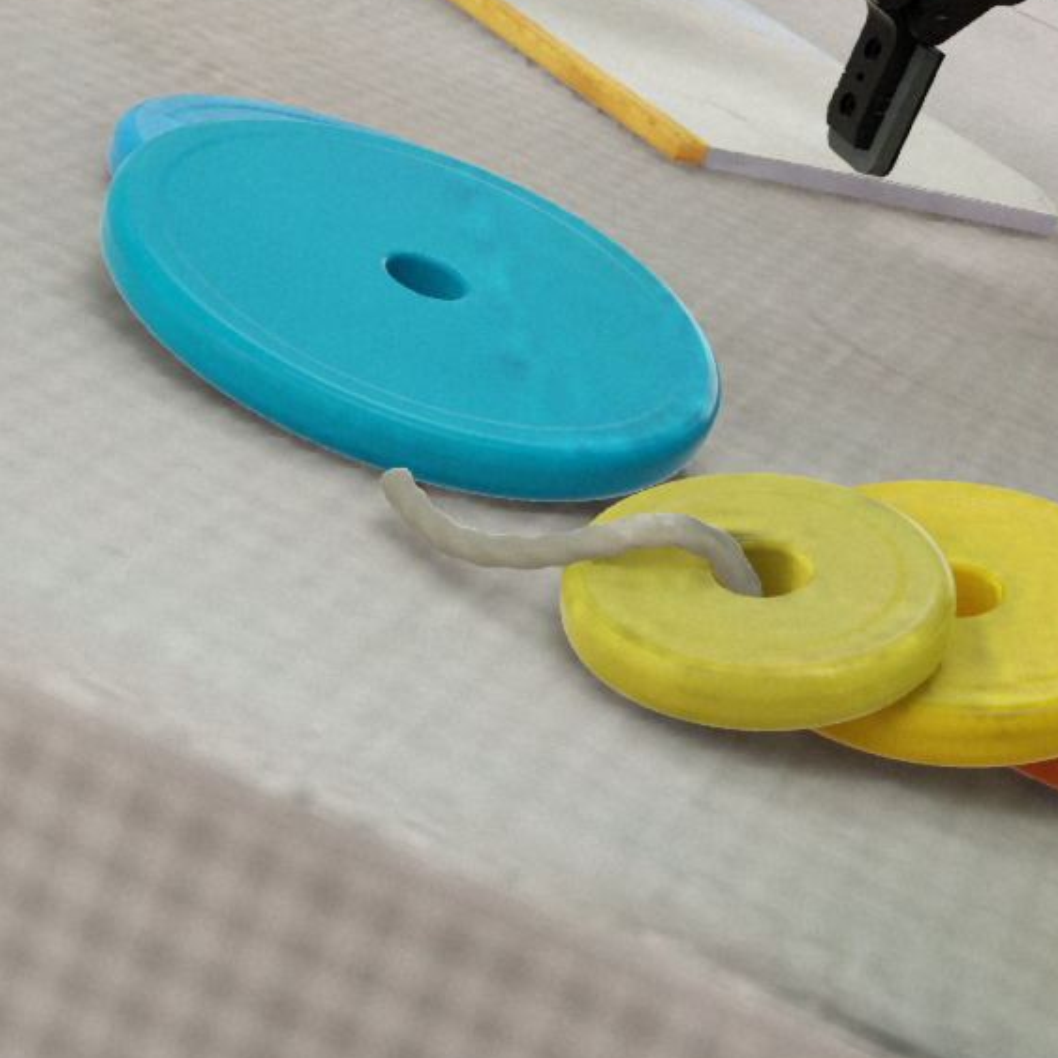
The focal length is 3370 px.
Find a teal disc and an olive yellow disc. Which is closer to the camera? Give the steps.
Teal disc: pixel (335, 232), depth ≈ 62.5 cm
Olive yellow disc: pixel (763, 622), depth ≈ 52.6 cm
Compare the depths: 52.6 < 62.5
Answer: olive yellow disc
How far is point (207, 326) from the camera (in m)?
0.577
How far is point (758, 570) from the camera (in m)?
0.549
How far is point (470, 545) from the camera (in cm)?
54.2
